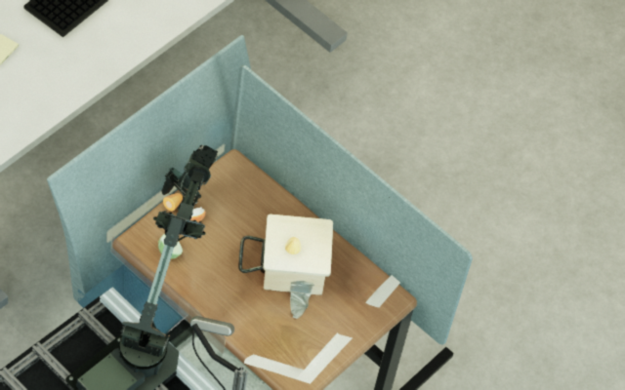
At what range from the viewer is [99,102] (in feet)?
17.958

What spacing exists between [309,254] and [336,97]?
50.81 inches

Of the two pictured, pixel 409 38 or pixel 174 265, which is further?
pixel 409 38

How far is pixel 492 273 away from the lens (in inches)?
208.13

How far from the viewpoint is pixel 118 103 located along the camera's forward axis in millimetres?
5479

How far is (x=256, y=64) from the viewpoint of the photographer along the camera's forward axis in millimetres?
5606

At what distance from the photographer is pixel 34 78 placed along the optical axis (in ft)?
15.095

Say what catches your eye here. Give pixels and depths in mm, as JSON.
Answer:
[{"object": "drawer box", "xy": [295, 274], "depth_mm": 4345}]

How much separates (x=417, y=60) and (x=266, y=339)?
1571 millimetres

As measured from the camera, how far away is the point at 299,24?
5.687 m

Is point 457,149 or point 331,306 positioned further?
point 457,149

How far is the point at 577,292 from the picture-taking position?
17.319ft

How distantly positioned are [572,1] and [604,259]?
3.005 feet

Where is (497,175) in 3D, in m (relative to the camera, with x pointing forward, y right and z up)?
(5.473, 0.517, 0.056)

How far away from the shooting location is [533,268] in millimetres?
5309

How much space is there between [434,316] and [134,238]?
0.703m

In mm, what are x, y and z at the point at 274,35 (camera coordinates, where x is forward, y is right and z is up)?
(5673, -109, 462)

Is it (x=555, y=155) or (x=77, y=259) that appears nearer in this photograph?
(x=77, y=259)
